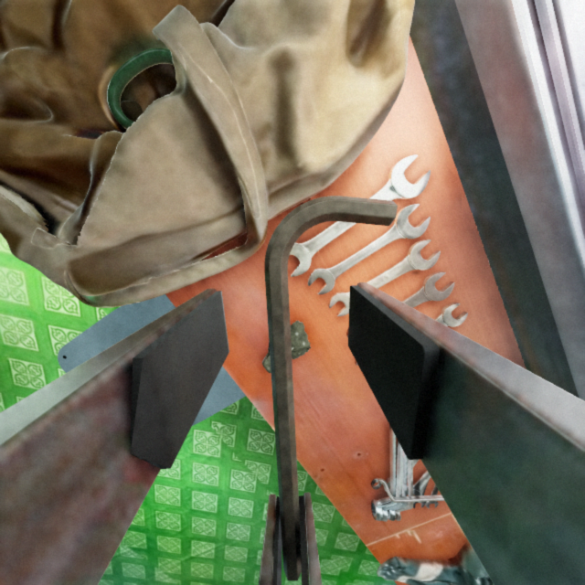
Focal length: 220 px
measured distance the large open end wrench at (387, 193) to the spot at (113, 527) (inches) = 10.7
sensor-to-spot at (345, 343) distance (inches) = 11.1
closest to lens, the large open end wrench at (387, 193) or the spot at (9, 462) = spot at (9, 462)
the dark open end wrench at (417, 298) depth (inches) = 10.3
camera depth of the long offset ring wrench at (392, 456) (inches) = 12.4
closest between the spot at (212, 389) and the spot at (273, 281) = spot at (273, 281)
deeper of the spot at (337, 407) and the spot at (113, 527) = spot at (337, 407)
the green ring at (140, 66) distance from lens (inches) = 6.8
